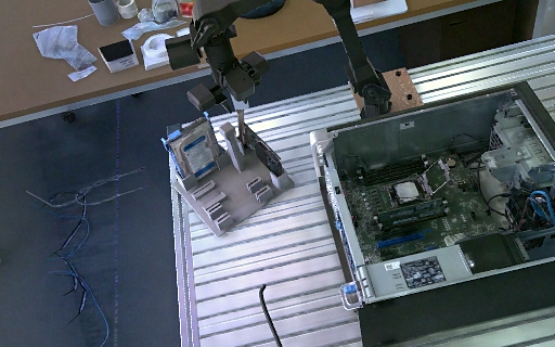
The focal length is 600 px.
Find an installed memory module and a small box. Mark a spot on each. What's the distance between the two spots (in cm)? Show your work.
Installed memory module: pixel (428, 214), depth ≈ 122.6 cm
Small box: pixel (125, 51), depth ≈ 192.2 cm
Gap across the image ≈ 92.6 cm
Depth gap = 192.2 - 122.6 = 69.6 cm
Straight-line distance = √(gap across the image² + depth gap²) = √(92.6² + 69.6²) = 115.8 cm
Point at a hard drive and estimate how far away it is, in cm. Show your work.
Position in the image: (191, 158)
Opposite edges: (173, 161), (215, 137)
Apparent size = √((215 - 173)² + (161 - 137)²) = 48 px
True size ≈ 11.1 cm
Depth = focal length × true size / apparent size = 600 × 11.1 / 48 = 138.8 cm
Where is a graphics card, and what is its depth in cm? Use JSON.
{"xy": [272, 161], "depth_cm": 136.7}
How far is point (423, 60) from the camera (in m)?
2.542
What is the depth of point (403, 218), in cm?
122.6
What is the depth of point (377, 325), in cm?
104.1
